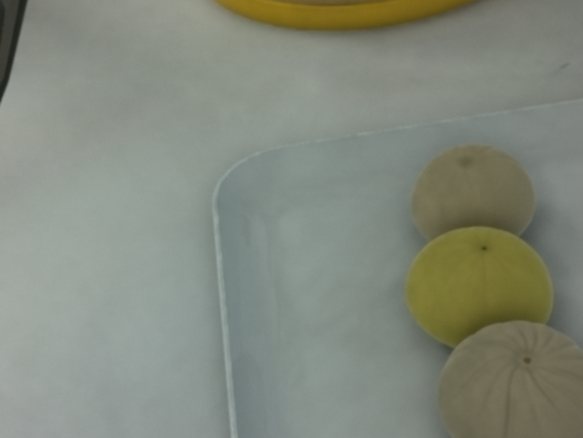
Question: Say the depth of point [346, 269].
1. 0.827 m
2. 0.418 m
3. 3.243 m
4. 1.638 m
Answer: 2

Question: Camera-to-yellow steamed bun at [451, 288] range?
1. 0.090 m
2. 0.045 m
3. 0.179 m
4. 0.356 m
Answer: 4

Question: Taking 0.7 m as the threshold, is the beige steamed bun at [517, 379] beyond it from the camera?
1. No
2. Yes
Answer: 1

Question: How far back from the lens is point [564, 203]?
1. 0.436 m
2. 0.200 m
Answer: 1

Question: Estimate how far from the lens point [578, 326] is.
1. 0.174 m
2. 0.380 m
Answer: 2

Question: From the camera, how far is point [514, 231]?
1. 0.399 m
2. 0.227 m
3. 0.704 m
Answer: 1

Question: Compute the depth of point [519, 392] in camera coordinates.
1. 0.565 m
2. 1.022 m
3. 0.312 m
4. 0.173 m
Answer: 3

